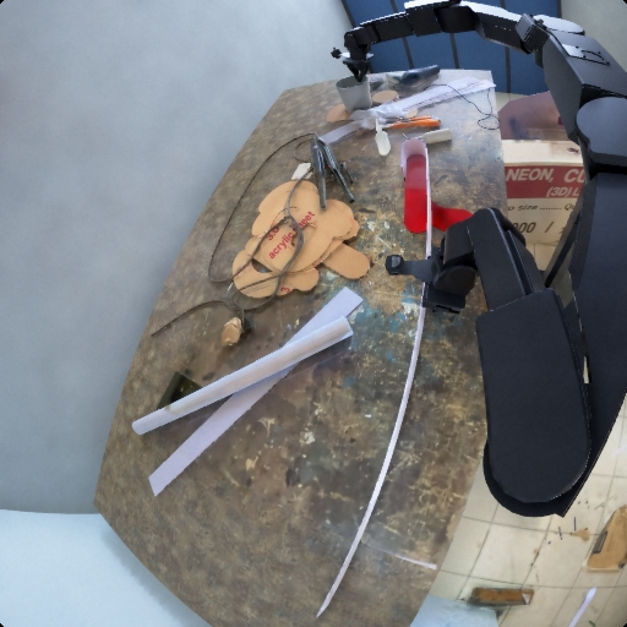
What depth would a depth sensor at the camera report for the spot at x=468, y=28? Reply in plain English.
Roughly 49.1 centimeters.
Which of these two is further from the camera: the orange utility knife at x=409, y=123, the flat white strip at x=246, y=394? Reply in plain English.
The orange utility knife is farther.
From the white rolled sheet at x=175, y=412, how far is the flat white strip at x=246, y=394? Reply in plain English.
approx 19.6 centimeters
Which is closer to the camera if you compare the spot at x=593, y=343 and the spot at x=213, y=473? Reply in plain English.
The spot at x=593, y=343, it seems.
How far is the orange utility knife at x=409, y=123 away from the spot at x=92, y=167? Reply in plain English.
101.9 centimeters or so.
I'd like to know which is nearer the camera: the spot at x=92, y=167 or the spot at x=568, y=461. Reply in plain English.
Looks like the spot at x=568, y=461.
